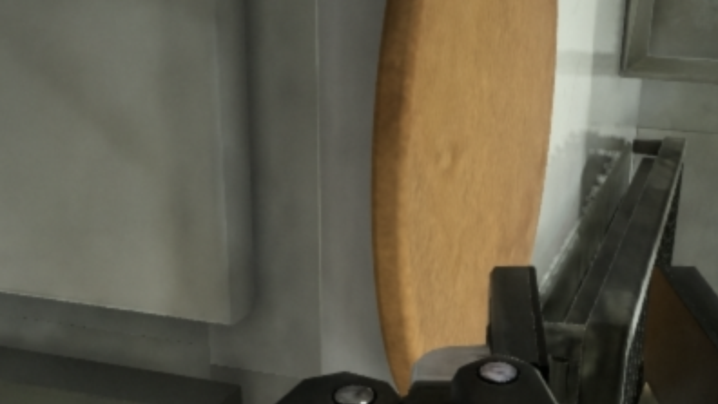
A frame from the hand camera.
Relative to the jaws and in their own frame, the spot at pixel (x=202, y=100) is 95 mm to the left, 3 mm up and 149 mm forward.
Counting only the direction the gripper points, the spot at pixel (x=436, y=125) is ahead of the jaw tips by 67 mm.
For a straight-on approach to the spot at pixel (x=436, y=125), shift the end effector 25 mm to the left and 16 mm up.
